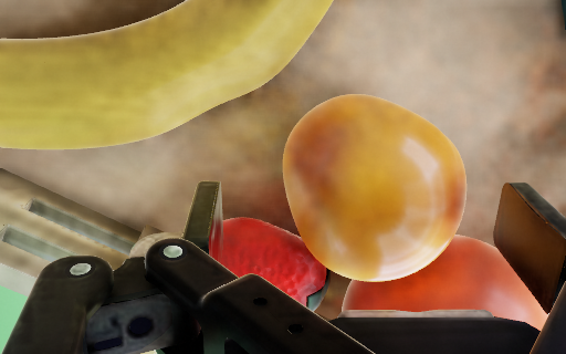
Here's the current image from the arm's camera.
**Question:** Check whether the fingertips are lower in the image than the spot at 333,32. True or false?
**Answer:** True

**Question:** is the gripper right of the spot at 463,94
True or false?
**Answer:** False

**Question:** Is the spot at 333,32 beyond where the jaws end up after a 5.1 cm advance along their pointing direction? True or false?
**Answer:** False

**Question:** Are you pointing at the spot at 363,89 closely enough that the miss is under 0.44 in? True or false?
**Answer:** False

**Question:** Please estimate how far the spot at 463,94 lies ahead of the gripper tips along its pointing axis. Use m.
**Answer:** 0.032 m

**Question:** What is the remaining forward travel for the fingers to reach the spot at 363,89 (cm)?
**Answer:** 3.3 cm

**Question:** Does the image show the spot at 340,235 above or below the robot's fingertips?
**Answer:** Below

